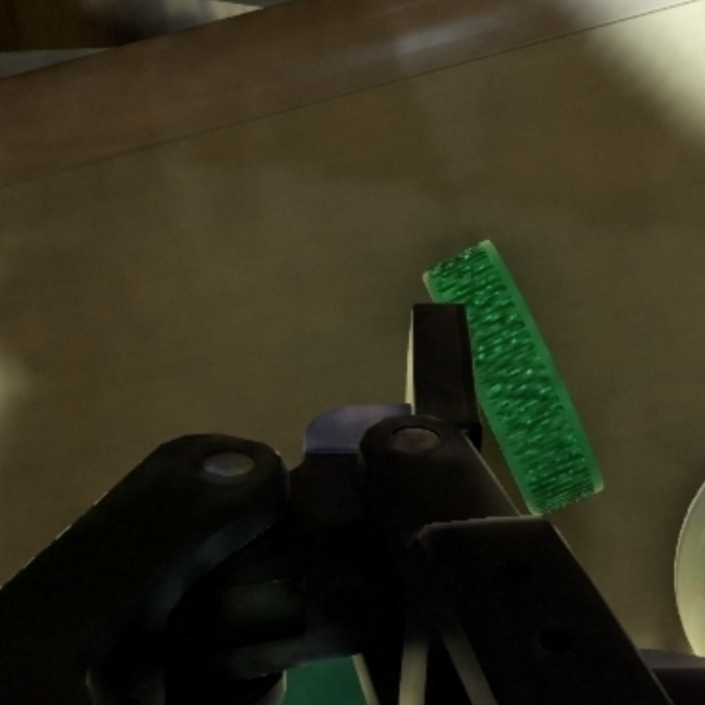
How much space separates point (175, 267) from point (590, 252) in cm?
10.0

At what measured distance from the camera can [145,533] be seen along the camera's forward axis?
112 mm

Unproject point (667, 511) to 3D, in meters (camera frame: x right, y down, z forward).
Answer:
(0.079, 0.040, 0.321)

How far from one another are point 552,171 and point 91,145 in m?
0.11

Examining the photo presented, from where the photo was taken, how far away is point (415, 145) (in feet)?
1.00

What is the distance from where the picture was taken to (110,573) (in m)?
0.11

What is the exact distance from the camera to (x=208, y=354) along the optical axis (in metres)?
0.31

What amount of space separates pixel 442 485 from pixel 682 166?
208mm

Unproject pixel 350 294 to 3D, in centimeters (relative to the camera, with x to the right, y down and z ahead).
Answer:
(0.0, -1.4, 31.1)

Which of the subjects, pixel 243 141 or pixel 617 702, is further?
pixel 243 141

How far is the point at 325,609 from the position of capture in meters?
0.13

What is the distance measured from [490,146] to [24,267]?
115mm

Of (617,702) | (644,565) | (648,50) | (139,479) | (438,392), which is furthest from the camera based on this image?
(644,565)

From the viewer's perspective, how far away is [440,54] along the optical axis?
0.30m

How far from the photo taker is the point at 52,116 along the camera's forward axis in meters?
0.30

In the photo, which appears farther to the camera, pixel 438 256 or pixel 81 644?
pixel 438 256

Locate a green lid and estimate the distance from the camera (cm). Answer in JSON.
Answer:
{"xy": [531, 404], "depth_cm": 25.4}

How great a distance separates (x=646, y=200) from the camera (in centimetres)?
30.7
